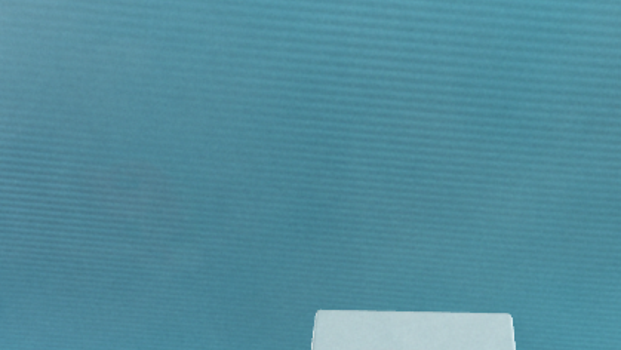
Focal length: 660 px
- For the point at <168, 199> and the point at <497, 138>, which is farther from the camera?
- the point at <168, 199>
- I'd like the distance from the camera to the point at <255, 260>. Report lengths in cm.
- ~17.4 cm
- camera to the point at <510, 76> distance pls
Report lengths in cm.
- ~13.1 cm
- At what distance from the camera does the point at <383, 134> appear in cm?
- ~14.4 cm
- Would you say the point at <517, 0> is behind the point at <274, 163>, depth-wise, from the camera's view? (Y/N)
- N
